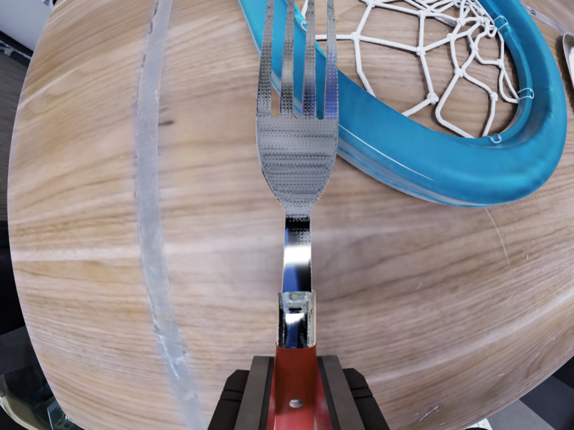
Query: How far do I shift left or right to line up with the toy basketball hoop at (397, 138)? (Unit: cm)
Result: right 4.8
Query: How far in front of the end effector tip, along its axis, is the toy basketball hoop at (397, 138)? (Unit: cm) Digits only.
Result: 4.0
